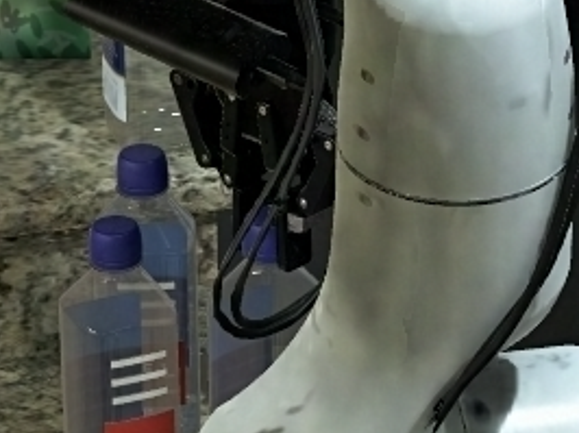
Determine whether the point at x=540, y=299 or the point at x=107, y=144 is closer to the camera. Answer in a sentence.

Between the point at x=540, y=299 and the point at x=107, y=144, the one that comes first in depth is the point at x=540, y=299.

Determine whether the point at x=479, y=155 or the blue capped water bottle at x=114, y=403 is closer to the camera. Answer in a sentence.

Between the point at x=479, y=155 and the blue capped water bottle at x=114, y=403, the one that comes first in depth is the point at x=479, y=155.

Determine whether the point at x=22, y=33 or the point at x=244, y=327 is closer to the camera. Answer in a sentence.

Between the point at x=22, y=33 and the point at x=244, y=327, the one that comes first in depth is the point at x=244, y=327.

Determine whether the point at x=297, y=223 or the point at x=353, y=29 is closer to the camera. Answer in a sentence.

Between the point at x=297, y=223 and the point at x=353, y=29, the one that comes first in depth is the point at x=353, y=29.

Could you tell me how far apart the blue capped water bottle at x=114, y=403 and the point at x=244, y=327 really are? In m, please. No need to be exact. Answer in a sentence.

The distance from the blue capped water bottle at x=114, y=403 to the point at x=244, y=327 is 0.3 meters.

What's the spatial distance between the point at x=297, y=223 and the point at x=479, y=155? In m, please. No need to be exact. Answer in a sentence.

A string stretched from the point at x=297, y=223 to the point at x=479, y=155 would measure 0.6 meters.

